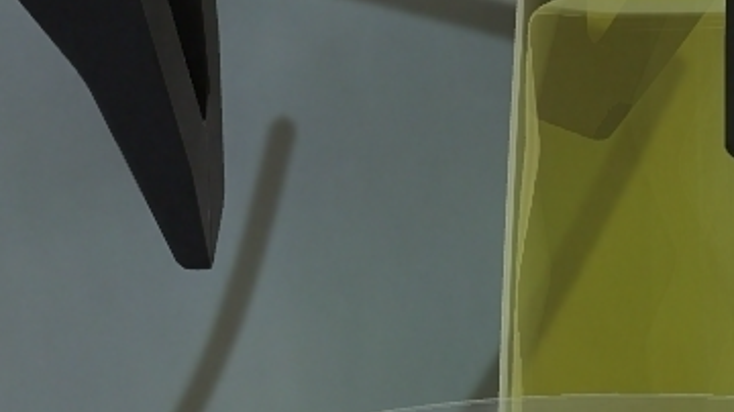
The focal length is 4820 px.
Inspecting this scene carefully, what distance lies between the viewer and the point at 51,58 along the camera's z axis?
892mm

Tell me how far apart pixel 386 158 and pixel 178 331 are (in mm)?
51

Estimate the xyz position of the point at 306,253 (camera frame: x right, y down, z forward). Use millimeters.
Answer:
(-11, 9, 898)

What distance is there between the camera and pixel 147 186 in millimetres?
475

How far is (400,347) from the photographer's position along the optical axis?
2.954 feet

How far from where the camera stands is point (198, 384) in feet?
2.957

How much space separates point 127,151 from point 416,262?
1.409 ft

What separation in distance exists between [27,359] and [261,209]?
52 millimetres

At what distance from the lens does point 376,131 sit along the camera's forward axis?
0.894 meters

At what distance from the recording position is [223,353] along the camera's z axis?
900mm

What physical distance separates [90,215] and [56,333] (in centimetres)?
2.3

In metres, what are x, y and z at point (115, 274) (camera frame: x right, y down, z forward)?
(-0.047, 0.013, 0.898)

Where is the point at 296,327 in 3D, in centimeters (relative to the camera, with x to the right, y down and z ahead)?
(-1.3, 2.3, 90.0)

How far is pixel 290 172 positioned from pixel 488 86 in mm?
40

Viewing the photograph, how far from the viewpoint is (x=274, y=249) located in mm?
898

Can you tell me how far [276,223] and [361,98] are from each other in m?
0.028

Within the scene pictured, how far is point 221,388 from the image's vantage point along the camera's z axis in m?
0.901

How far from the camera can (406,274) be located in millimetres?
898
